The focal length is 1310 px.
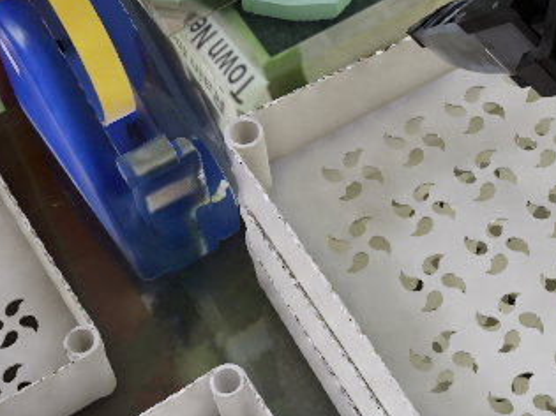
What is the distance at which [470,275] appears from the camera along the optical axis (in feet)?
1.950

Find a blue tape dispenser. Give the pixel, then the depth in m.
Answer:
(163,215), 0.697 m

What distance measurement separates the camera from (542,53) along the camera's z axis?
1.444ft

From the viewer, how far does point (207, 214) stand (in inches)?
28.30

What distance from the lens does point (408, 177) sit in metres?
0.627

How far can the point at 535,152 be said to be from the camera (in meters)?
0.627

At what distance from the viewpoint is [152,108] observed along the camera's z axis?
0.730 metres

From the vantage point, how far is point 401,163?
2.072ft

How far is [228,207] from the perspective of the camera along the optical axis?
2.374ft

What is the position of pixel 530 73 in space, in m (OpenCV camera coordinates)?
(0.088, -0.047, 0.449)

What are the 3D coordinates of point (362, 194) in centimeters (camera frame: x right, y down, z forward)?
(4.0, -0.6, 62.4)
